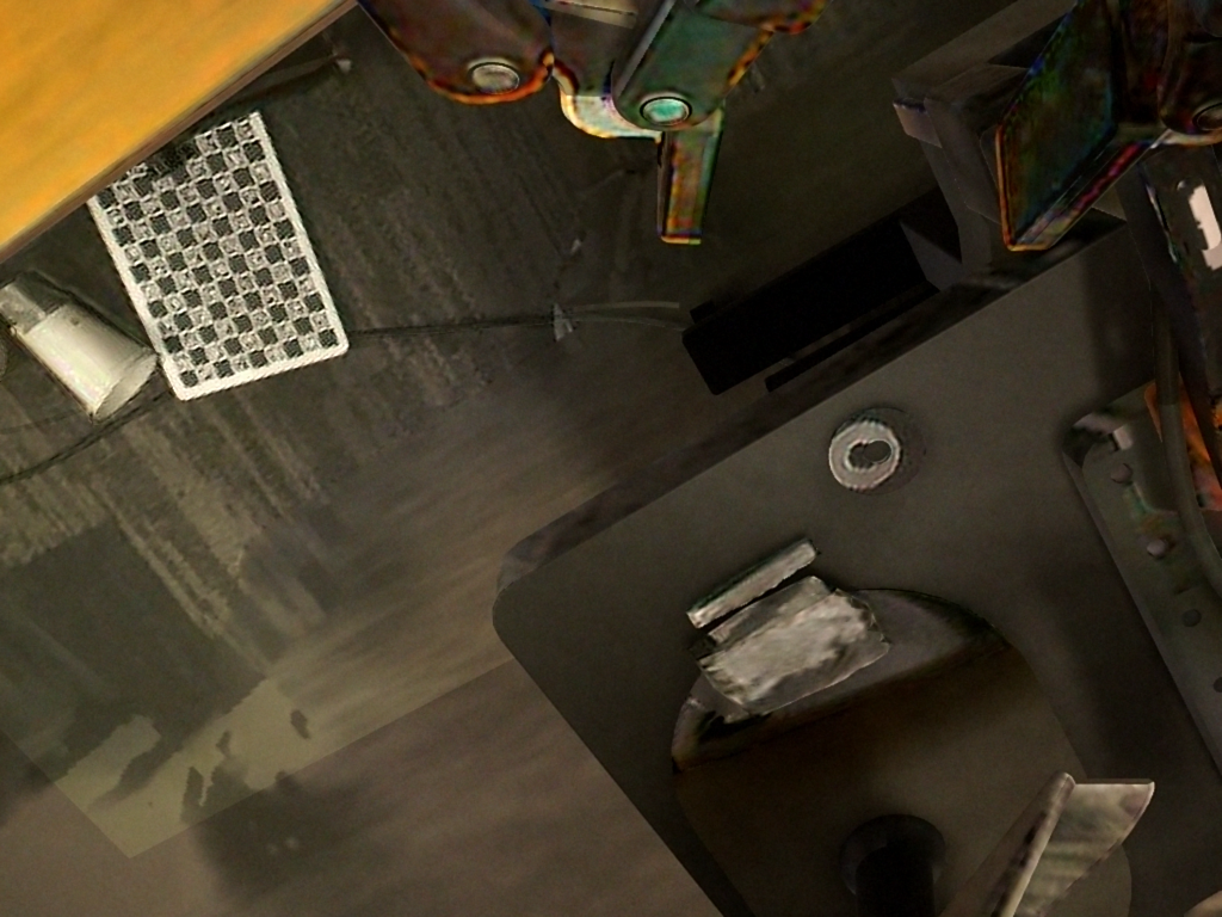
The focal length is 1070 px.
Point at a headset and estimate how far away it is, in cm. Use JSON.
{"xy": [1082, 822], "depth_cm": 21.1}
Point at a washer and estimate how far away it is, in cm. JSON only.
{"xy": [862, 481], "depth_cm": 28.5}
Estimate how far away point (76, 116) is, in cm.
22.8
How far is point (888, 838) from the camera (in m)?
0.324
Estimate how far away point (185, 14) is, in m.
0.221
